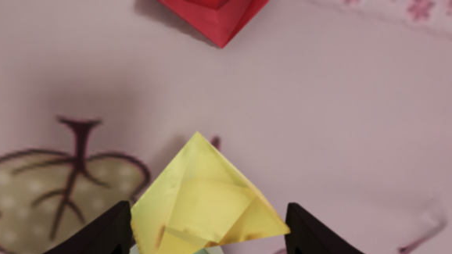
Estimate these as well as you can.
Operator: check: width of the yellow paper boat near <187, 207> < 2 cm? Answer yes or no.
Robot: no
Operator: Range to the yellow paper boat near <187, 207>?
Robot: 11.4 cm
